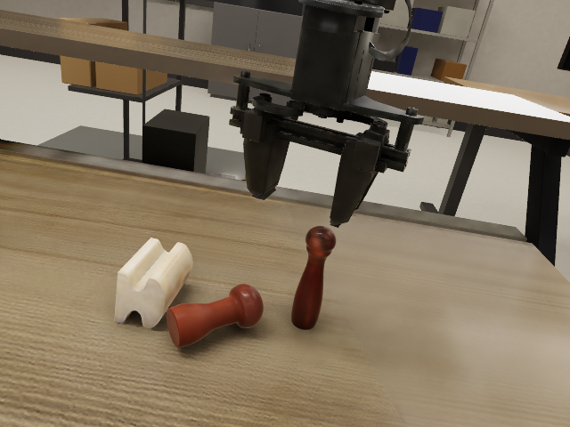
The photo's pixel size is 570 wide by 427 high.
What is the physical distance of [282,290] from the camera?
316 mm

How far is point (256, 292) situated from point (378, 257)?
15.6 cm

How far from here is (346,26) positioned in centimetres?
19.0

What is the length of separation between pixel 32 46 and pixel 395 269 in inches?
15.46

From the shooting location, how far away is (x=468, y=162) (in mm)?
2008

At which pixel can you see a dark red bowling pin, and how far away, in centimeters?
(317, 253), 25.4 centimeters

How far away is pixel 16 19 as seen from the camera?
0.482 metres

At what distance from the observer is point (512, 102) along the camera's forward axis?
1.552 ft

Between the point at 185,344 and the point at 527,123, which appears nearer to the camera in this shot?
the point at 185,344

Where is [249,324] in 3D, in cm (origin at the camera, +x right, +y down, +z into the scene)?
(-2.2, 6.8, 26.1)

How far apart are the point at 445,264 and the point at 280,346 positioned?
20.0 centimetres

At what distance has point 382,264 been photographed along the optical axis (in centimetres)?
37.3

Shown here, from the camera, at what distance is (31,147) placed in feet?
1.631

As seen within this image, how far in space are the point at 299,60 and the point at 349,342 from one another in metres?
0.176

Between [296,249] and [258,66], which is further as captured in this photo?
[258,66]

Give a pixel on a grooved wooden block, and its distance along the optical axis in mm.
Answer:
(150, 296), 252 mm

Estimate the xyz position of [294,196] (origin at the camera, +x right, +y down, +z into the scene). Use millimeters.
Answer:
(11, -20, 483)

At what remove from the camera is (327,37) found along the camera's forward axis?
0.196 meters

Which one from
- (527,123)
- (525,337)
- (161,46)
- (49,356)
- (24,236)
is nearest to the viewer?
(49,356)
